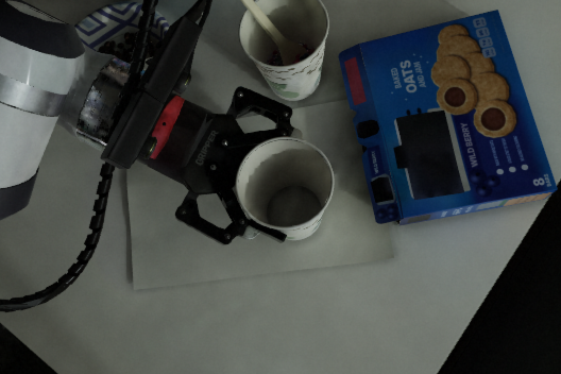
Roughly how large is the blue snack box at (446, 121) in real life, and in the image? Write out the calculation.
Physical size ≈ 20.1 cm
Opposite edges: (424, 27), (468, 213)
Size in the image = √((468 − 424)² + (213 − 27)²) = 191 px
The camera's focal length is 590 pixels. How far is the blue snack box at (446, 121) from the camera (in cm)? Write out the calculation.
Depth = focal length × physical size ÷ size in the image = 590 × 20.1 ÷ 191 = 62.1 cm
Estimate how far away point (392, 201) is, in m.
0.586
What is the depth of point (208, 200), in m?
0.669
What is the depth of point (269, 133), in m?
0.560
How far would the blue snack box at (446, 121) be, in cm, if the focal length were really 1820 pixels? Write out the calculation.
Depth = focal length × physical size ÷ size in the image = 1820 × 20.1 ÷ 191 = 191.5 cm
